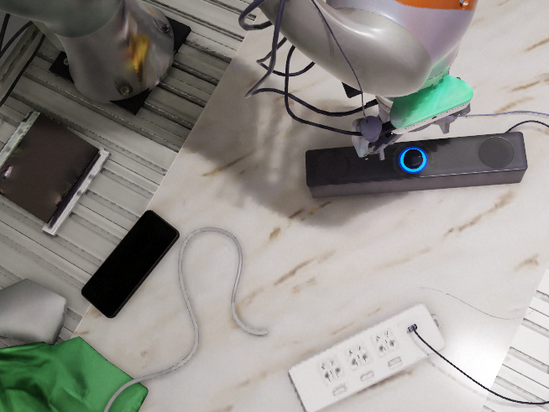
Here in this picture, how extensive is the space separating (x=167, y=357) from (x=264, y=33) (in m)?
0.562

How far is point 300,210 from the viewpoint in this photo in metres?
1.055

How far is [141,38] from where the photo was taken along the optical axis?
43.79 inches

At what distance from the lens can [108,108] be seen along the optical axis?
118.0 cm

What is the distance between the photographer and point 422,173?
38.39 inches

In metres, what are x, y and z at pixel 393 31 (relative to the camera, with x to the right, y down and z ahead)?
(0.093, -0.137, 0.532)

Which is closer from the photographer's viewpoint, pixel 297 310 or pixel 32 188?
pixel 297 310

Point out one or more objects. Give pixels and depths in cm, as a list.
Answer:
- grey faceted block [25, 320]: 106.6 cm
- dark square panel [49, 167]: 115.2 cm
- black smartphone [138, 247]: 107.5 cm
- dark grey speaker [463, 159]: 97.0 cm
- white power strip [378, 361]: 93.8 cm

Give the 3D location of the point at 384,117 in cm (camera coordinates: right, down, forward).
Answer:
(12.9, -10.3, 79.5)

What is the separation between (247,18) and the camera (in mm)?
1184

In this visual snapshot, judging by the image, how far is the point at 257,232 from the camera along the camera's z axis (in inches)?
41.60

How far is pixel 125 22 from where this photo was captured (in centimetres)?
106.9

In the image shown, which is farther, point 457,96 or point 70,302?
point 70,302

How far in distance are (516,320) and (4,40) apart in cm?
188.9

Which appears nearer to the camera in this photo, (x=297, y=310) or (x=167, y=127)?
(x=297, y=310)

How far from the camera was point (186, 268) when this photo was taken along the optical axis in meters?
1.060

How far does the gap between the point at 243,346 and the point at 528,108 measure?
56.3 centimetres

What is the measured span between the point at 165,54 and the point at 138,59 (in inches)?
2.24
